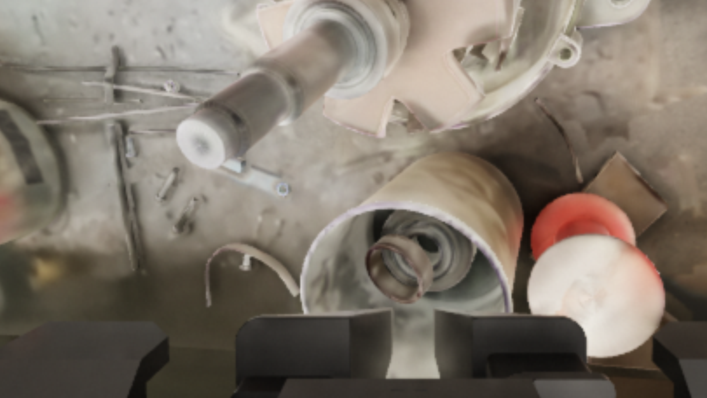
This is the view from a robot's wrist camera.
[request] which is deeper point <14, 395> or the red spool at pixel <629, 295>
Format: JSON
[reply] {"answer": "red spool at pixel <629, 295>"}
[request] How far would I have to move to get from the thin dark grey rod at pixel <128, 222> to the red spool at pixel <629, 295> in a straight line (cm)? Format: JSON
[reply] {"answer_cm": 33.6}
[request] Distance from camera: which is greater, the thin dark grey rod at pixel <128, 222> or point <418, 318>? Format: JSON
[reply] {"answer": "thin dark grey rod at pixel <128, 222>"}
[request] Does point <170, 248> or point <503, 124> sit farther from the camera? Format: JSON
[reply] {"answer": "point <170, 248>"}
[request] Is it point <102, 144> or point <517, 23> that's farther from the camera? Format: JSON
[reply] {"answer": "point <102, 144>"}
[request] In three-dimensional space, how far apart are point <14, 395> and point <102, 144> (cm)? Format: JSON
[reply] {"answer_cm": 30.0}
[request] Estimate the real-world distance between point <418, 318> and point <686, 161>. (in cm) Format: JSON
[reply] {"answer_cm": 16.2}
